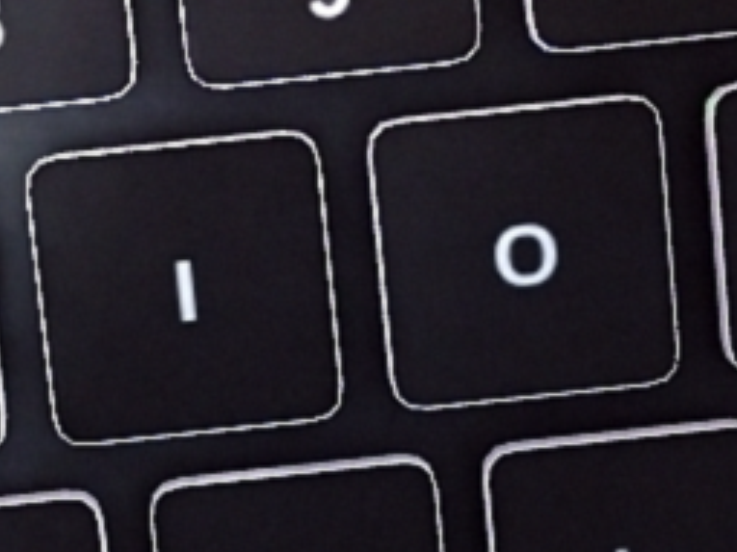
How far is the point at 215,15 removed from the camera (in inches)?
4.31

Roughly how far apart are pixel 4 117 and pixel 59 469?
0.063ft

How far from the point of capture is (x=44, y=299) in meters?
0.111

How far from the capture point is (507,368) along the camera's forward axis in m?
0.113

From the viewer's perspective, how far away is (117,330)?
0.366 ft

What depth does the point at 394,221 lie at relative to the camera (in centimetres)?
11.2

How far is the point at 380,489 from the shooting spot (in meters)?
0.114

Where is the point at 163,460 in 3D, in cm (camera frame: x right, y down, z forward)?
(-1.1, 1.0, 11.5)

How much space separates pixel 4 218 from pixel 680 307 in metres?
0.037

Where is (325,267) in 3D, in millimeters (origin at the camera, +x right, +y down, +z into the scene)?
(-2, 0, 112)

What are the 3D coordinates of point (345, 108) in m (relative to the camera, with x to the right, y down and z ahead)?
(-0.001, -0.009, 0.113)

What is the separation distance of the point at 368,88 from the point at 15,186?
0.76 inches

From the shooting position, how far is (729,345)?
114 mm

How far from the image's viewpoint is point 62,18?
0.358 feet

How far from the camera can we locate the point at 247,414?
11.3 cm
